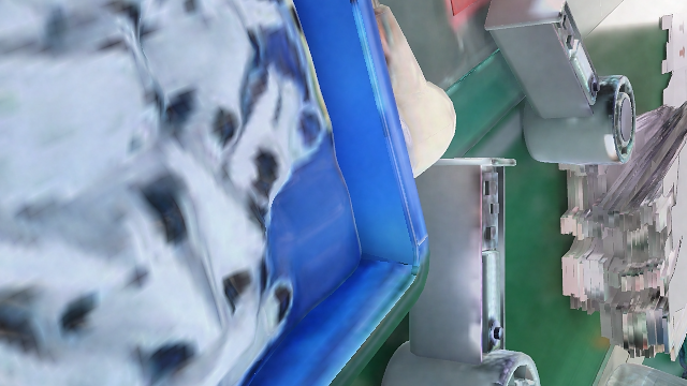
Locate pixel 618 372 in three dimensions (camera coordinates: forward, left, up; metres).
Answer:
(0.650, -0.252, -0.164)

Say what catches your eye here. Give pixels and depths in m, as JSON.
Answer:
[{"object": "handheld fan", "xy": [597, 132], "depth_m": 0.453}]

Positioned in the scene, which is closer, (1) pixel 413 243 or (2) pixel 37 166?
(2) pixel 37 166

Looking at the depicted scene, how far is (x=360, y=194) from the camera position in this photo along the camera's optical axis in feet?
0.890

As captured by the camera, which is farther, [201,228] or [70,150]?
[201,228]

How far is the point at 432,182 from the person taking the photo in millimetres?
342

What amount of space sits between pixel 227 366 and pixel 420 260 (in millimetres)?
97

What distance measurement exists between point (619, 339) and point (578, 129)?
0.198m

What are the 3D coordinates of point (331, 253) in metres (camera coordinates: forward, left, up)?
(0.264, 0.005, -0.023)

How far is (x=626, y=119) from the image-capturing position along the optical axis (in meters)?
0.466

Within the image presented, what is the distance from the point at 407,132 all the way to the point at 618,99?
0.241 meters

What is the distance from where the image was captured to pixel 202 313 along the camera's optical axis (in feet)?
0.638

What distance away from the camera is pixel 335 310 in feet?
0.852

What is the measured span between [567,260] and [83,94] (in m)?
0.470

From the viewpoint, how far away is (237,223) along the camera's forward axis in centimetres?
20.8

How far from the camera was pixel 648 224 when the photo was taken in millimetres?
511

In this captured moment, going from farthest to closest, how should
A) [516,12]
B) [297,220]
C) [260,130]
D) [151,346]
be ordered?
[516,12]
[297,220]
[260,130]
[151,346]

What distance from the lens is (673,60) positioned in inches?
33.48
